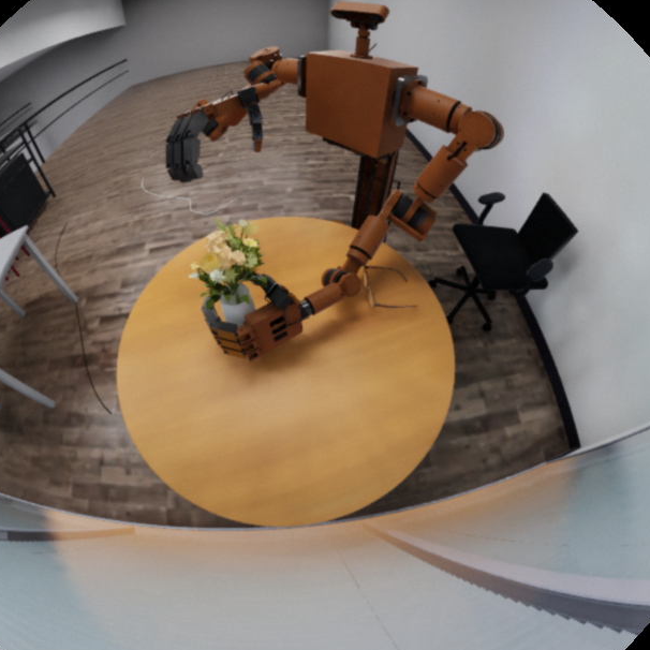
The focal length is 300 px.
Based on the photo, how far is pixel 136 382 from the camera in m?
0.720

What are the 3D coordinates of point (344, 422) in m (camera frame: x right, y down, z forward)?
(0.049, 0.234, 0.708)

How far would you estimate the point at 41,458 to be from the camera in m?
1.128

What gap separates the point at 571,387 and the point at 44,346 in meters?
3.536

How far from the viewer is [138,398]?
27.44 inches

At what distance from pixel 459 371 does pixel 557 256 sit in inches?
38.55

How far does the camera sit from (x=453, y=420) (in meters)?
1.457

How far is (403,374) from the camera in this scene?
78.2 centimetres

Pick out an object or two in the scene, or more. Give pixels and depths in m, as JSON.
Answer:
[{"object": "flower bouquet", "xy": [223, 264], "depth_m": 0.569}, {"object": "office chair", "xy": [517, 259], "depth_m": 1.461}]

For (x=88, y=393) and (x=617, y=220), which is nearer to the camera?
(x=617, y=220)

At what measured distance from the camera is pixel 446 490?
1263 millimetres

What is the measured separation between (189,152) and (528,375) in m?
2.030

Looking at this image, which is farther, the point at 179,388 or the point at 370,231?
the point at 370,231

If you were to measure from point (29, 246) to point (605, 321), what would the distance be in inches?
131.91

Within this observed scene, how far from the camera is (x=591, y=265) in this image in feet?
3.989

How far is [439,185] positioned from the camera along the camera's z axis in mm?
697

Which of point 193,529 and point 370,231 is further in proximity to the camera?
point 193,529

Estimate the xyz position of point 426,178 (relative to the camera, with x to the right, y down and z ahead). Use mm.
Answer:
(267, -384, 705)
